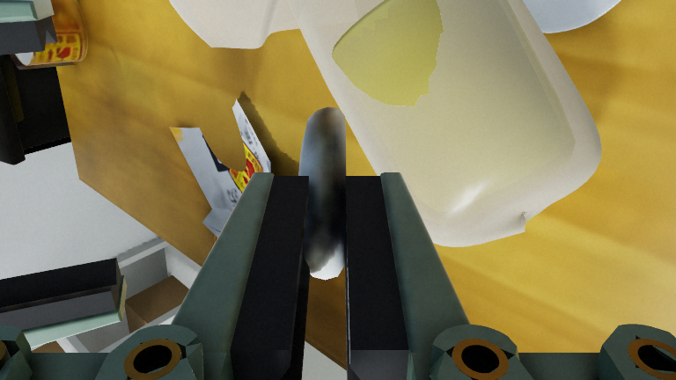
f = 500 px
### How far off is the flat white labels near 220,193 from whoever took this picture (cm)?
About 44.7 centimeters.

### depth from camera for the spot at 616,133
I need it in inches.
About 8.6 inches.

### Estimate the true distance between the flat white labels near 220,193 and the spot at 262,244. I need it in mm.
About 375 millimeters.

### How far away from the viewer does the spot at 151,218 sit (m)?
About 0.575 meters.

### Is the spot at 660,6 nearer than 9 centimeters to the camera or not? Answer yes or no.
No.

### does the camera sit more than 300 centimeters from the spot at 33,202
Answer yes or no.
No.

